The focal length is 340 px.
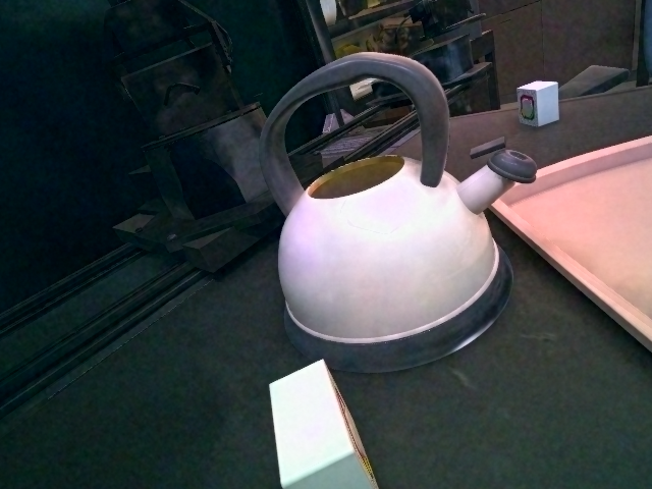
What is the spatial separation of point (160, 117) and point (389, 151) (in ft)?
0.905

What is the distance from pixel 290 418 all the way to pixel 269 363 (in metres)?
0.083

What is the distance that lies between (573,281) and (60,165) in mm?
523

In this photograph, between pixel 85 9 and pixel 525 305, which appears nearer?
pixel 525 305

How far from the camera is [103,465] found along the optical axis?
164mm

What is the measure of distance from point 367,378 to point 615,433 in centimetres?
8.7

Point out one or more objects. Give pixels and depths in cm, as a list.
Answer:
- white kettle (364,231): 14.7 cm

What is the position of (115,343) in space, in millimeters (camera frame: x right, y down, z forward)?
(-159, 75, 261)

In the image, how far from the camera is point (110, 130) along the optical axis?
464 mm

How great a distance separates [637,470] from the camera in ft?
0.311

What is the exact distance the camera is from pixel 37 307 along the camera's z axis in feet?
1.225

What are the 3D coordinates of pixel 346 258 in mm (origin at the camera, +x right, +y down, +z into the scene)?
(9, 6, 148)

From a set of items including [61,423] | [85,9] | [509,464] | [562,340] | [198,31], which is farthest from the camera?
[85,9]

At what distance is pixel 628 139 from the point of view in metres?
0.261

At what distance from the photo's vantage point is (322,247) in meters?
0.154

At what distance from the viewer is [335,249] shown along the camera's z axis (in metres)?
0.150

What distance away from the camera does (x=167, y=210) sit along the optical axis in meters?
0.402

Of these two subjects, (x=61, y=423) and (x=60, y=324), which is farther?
(x=60, y=324)
